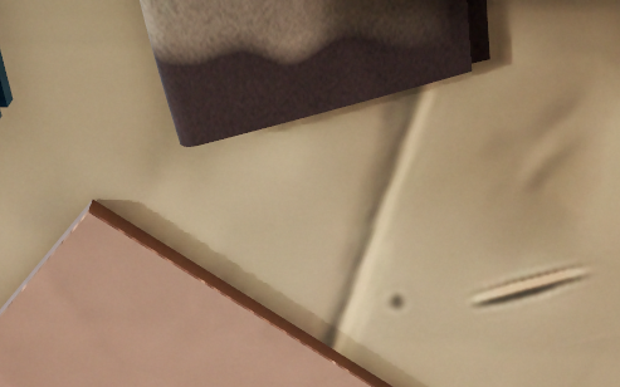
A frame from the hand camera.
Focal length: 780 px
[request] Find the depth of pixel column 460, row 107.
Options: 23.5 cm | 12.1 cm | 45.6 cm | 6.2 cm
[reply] 12.1 cm
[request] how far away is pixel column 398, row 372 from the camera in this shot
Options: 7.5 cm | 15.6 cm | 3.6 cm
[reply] 15.6 cm
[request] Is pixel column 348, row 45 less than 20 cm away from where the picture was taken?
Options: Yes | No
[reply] Yes
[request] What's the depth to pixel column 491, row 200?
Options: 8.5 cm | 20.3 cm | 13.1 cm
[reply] 13.1 cm
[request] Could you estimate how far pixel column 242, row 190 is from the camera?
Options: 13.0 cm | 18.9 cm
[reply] 13.0 cm
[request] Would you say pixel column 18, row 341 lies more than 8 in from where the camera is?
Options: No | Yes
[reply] No
